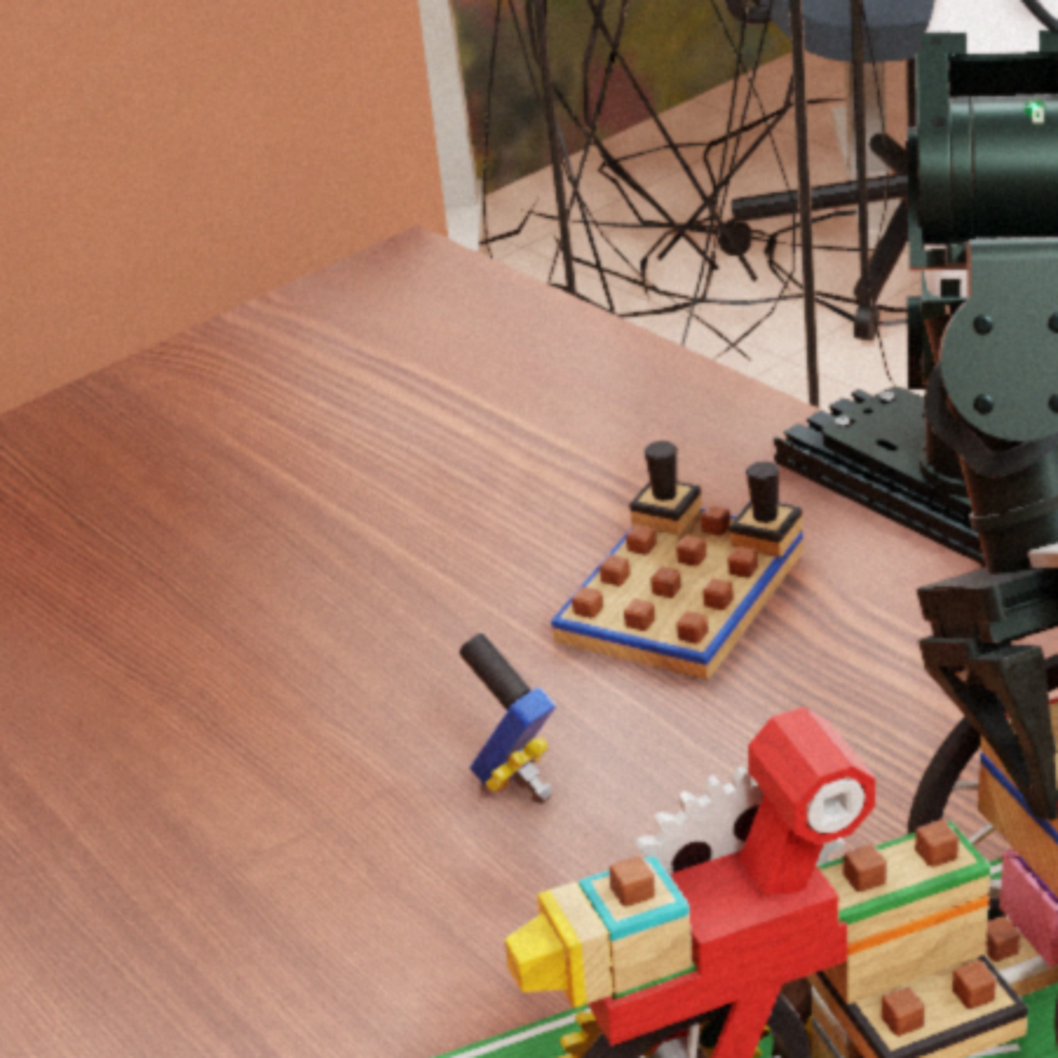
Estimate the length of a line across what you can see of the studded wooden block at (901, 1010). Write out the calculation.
Physical size ≈ 6.5 cm
Edge pixels: (846, 1032), (999, 972)
Size in pixels = √((999 − 846)² + (1032 − 972)²) = 164 px
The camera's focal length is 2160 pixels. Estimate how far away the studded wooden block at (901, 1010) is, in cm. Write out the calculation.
Distance from the camera = focal length × physical size ÷ size in pixels = 2160 × 6.5 ÷ 164 = 85.6 cm
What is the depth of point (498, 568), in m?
1.253
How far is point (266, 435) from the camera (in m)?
1.391
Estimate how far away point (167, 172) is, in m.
1.458
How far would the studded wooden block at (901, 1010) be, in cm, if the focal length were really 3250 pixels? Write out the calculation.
Distance from the camera = focal length × physical size ÷ size in pixels = 3250 × 6.5 ÷ 164 = 128.8 cm
